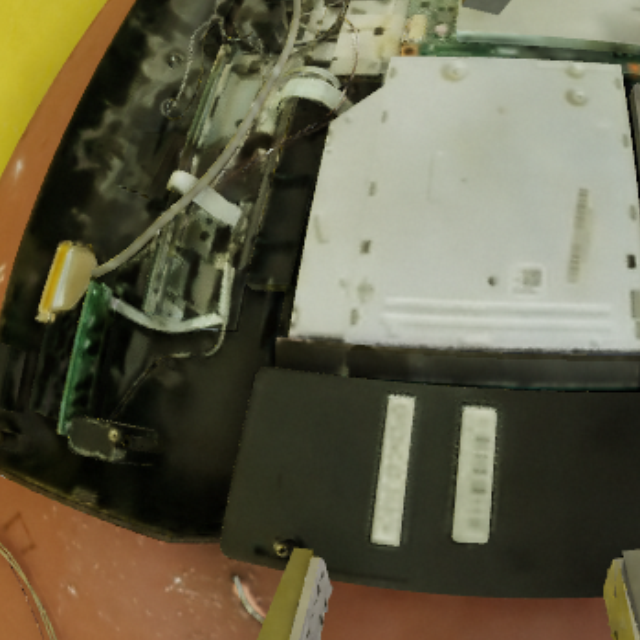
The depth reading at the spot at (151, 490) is 0.20 metres.
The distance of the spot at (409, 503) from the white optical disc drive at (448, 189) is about 0.11 metres.
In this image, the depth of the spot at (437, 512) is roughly 0.16 metres.
